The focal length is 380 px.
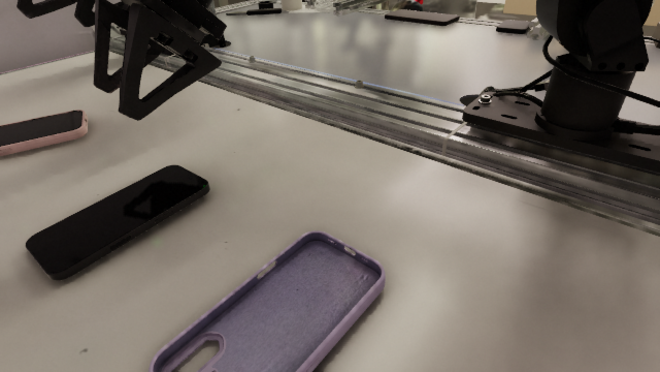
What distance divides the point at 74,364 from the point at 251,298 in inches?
4.42

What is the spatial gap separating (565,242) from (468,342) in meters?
0.130

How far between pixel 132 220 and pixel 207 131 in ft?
0.620

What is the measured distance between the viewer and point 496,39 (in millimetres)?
743

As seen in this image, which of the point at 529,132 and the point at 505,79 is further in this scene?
the point at 505,79

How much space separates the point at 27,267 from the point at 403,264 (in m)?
0.302

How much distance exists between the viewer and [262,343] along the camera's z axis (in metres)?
0.235

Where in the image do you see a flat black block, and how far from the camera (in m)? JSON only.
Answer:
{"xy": [505, 26], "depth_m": 0.781}

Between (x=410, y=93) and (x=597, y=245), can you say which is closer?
(x=597, y=245)

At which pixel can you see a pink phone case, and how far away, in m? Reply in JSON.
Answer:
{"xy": [18, 147], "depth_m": 0.463}

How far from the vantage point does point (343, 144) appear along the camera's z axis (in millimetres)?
445

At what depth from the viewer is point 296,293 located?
26.5 centimetres

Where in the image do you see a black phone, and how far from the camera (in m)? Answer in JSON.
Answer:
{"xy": [71, 250], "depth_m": 0.305}

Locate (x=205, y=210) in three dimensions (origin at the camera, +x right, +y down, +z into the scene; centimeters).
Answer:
(-11.7, 2.3, 35.5)

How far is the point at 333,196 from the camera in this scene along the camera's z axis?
1.188ft

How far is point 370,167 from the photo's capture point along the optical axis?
400 mm

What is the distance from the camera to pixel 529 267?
27.9 centimetres

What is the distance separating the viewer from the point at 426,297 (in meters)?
0.262

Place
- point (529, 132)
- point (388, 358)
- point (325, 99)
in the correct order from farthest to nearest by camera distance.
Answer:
point (325, 99) → point (529, 132) → point (388, 358)

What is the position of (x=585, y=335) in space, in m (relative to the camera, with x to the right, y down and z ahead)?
(0.157, 0.092, 0.233)

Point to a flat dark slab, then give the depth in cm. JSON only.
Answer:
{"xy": [419, 19], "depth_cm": 87.7}

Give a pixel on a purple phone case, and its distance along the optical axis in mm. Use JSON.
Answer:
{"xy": [285, 339], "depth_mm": 237}

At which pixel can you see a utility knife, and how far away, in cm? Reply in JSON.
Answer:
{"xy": [259, 10], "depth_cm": 105.3}
